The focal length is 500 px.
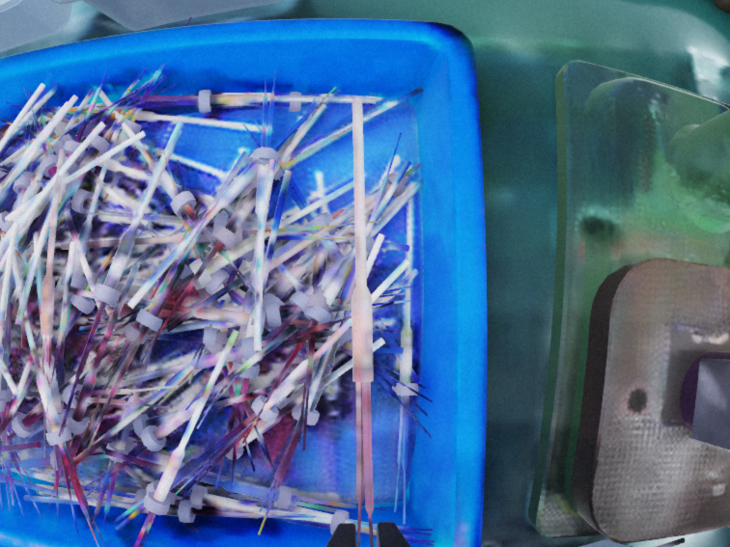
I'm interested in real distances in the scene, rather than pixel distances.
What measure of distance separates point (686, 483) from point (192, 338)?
0.20 metres

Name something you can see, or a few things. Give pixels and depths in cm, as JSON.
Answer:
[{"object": "green press", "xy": [680, 369], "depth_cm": 16.2}]

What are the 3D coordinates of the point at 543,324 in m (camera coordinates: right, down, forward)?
(0.076, 0.022, 0.205)

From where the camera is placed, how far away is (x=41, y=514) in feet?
0.51

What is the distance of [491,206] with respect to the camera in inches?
8.26

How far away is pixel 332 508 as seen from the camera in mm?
185

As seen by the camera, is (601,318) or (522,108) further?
(522,108)

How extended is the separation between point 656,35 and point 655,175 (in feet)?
0.35

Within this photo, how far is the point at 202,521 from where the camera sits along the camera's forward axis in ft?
0.58

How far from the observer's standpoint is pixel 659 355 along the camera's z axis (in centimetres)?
16.2

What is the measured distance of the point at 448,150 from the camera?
0.17 meters

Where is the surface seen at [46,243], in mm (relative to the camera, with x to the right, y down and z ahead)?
(-127, -13, 173)

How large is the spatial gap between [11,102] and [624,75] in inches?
11.45

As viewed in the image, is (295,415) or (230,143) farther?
(230,143)

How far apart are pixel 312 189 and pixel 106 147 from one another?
8.4 cm

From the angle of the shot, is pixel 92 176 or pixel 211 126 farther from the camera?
pixel 211 126

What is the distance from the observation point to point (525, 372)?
0.665ft

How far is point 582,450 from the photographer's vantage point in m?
0.17
